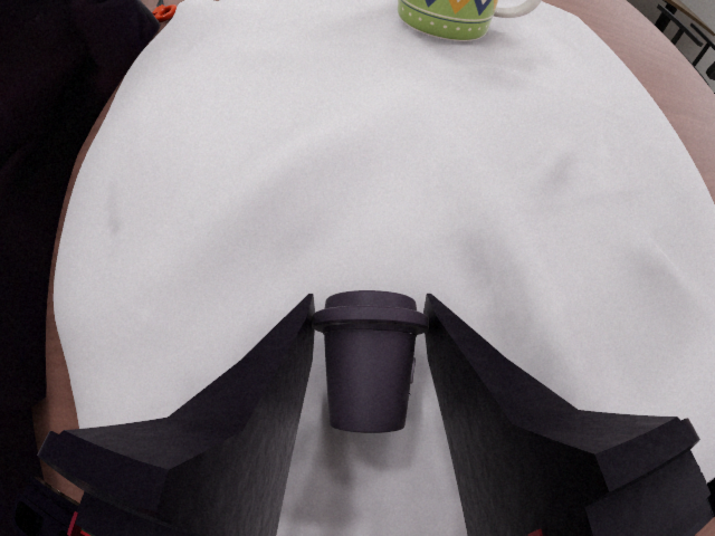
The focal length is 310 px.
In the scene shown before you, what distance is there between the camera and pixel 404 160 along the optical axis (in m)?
0.149

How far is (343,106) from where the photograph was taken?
0.520ft

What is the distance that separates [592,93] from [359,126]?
20.6 centimetres

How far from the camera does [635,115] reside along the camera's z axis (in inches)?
6.71

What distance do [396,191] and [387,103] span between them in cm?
5.6

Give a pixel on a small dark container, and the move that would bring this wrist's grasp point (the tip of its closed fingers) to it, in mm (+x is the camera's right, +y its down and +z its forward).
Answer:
(360, 354), offset (-3, 10, -21)

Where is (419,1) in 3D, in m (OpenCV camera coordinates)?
(0.044, -0.189, 0.162)

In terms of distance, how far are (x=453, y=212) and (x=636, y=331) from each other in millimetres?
124

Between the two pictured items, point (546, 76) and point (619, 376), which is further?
point (546, 76)

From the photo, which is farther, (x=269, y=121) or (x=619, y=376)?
(x=269, y=121)

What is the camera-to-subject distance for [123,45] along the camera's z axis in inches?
7.42

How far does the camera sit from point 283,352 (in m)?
0.071

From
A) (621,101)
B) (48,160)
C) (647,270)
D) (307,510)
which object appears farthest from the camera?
(621,101)

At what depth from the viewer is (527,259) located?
116 mm

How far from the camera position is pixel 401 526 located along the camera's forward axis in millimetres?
94

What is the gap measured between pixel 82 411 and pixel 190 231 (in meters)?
0.113

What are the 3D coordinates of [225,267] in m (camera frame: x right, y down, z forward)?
(-0.057, 0.000, 0.127)

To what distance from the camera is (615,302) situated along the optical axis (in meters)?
0.125
